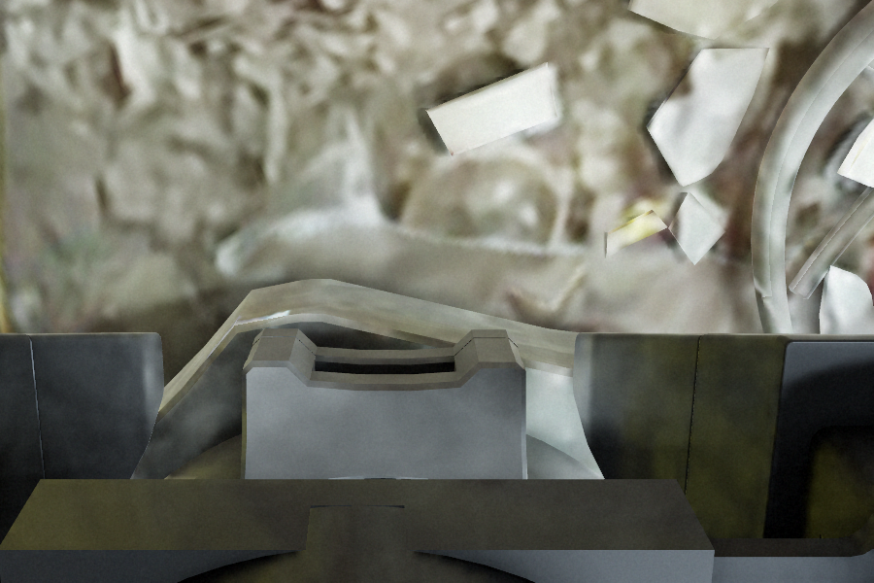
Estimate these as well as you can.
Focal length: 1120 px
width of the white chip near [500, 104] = 0.4 inches.
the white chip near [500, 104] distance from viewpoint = 8.8 inches.
